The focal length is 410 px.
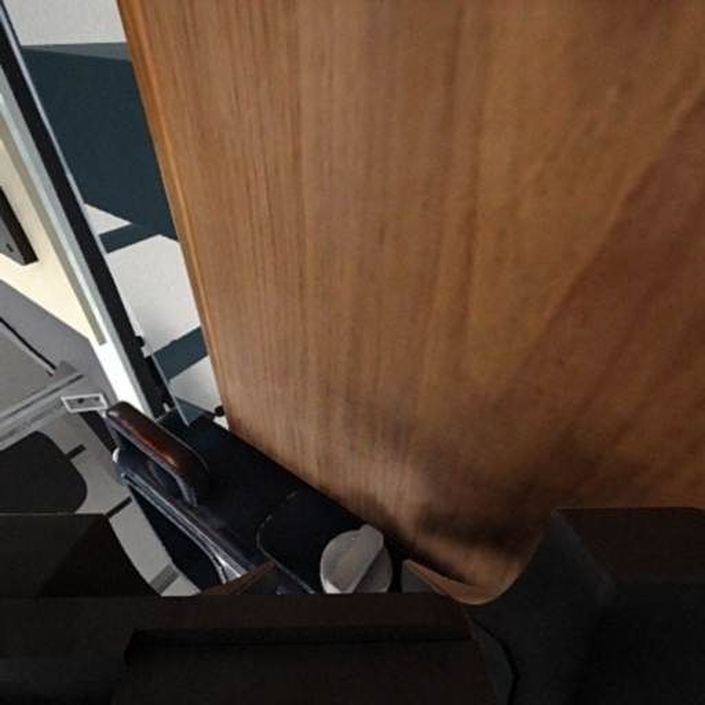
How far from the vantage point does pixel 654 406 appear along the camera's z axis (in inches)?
3.20

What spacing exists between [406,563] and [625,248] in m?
0.12

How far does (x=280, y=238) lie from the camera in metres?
0.12

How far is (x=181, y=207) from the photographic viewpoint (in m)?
0.14

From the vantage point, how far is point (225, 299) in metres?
0.15

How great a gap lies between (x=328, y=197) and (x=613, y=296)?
0.07 metres

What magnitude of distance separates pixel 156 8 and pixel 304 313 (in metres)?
0.09

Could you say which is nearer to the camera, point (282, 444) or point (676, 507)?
point (676, 507)

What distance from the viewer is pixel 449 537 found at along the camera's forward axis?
14.9 cm

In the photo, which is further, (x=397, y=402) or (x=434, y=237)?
(x=397, y=402)

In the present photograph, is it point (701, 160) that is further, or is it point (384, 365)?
point (384, 365)

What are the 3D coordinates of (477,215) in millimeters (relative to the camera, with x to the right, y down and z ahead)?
(25, -27, 82)

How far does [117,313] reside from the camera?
25.7 cm

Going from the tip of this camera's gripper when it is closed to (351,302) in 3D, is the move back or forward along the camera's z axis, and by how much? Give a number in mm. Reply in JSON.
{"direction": "back", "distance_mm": 32}

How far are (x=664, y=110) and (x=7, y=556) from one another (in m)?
0.10

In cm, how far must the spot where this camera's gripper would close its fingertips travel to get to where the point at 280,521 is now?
3.9

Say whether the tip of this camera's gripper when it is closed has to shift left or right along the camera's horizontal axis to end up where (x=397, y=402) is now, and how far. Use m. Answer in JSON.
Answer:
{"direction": "right", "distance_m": 0.018}

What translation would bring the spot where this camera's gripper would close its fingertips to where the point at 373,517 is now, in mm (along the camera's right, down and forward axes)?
(14, -9, 27)

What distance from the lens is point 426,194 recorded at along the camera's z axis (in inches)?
3.41

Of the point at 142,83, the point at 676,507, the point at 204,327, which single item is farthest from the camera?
the point at 204,327

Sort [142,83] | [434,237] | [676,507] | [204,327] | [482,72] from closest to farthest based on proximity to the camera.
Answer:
[676,507], [482,72], [434,237], [142,83], [204,327]

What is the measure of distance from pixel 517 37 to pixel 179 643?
3.51 inches

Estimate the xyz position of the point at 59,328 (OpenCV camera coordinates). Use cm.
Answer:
(-24.3, -2.0, 34.2)

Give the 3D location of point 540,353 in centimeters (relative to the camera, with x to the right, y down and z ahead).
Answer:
(4.1, 0.0, 9.0)

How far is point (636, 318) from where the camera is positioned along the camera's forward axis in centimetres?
7.5

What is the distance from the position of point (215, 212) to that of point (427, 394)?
0.286 feet

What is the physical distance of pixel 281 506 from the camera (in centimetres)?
18.2
